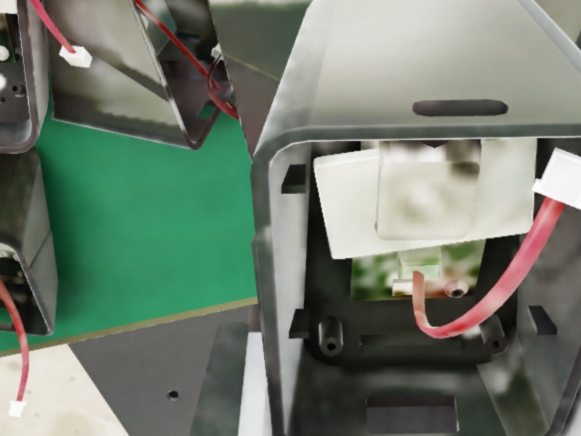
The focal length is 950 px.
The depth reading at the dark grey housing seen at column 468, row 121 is 0.090 metres.
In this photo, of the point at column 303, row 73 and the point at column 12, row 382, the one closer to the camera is the point at column 303, row 73.
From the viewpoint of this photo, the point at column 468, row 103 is 0.094 metres away.
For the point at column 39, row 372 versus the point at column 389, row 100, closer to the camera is the point at column 389, row 100.
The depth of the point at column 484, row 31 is 0.109 metres.
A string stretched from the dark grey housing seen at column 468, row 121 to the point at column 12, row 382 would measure 1.436 metres.
